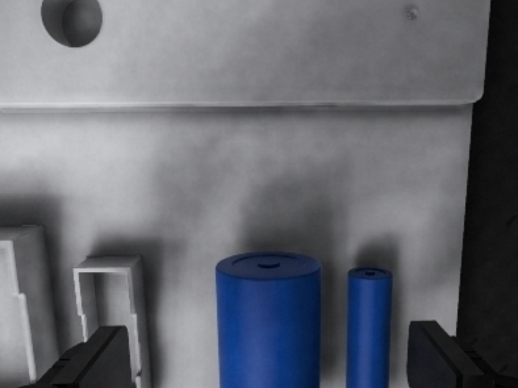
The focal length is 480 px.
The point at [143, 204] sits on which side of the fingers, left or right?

Left

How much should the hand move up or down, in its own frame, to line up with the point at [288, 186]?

48 millimetres up

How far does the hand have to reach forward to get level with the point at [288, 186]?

18 millimetres

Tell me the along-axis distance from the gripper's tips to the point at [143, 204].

19 millimetres

